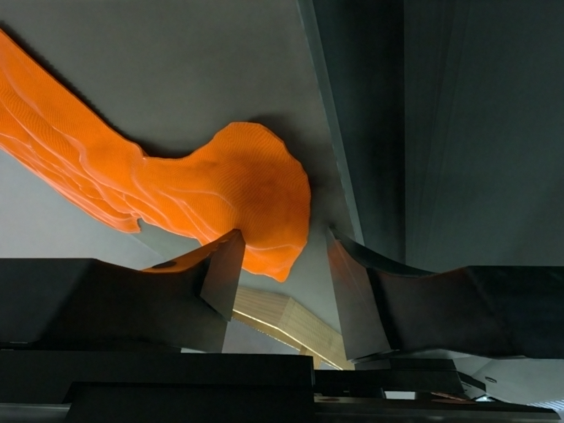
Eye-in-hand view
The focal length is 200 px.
Q: Check: the orange garment at (x=234, y=194) nearer than 7 cm to camera? Write 1 for yes and 0 for no.
A: 0
Q: Estimate how far from the lens the spot at (x=534, y=85) is. Report lengths in cm.
A: 4.9
Q: Is the spot at (x=261, y=129) more distant from the camera than 15 cm? Write 1 for yes and 0 for no.
A: 0
Q: Am I right that the spot at (x=252, y=45) is closer to the camera than the spot at (x=371, y=229), or not? Write 1 for yes and 0 for no.
A: 1
Q: From this vantage point, how far off is the spot at (x=119, y=126)? Report lengths in cm.
A: 16.2
